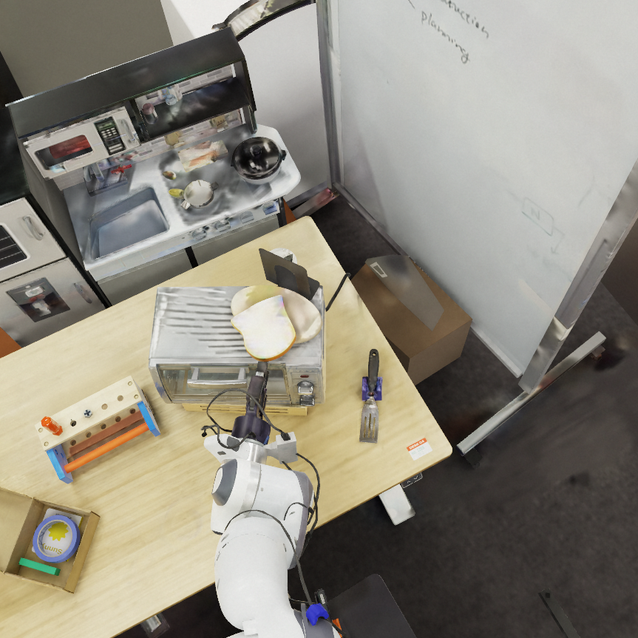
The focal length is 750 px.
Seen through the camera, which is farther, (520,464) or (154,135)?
(520,464)

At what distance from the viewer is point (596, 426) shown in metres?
2.677

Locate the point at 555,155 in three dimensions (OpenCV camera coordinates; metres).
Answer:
(0.530, -0.368, 1.699)

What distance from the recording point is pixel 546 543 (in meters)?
2.527

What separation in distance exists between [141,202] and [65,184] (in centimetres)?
22.6

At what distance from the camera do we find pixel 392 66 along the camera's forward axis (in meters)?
2.037

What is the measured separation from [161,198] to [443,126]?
2.651 feet

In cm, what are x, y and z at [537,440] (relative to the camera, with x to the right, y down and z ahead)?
(74.8, 41.3, 266.5)

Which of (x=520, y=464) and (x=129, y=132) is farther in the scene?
(x=520, y=464)

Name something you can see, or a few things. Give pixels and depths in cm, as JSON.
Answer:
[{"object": "black stand", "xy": [299, 279], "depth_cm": 164.2}, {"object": "toy bread slice", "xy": [267, 319], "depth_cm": 165.4}, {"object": "blue masking tape", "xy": [54, 518], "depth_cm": 175.0}, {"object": "spatula", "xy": [375, 392], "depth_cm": 184.1}]

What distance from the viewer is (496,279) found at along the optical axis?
2.313 metres

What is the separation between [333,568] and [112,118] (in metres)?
1.583

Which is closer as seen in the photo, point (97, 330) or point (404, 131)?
point (97, 330)

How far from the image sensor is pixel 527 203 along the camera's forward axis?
1915mm

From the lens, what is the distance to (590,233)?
69.98 inches

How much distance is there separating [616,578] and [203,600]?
1.311 meters

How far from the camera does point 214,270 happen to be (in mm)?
2038

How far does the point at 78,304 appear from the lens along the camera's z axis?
218.3 centimetres
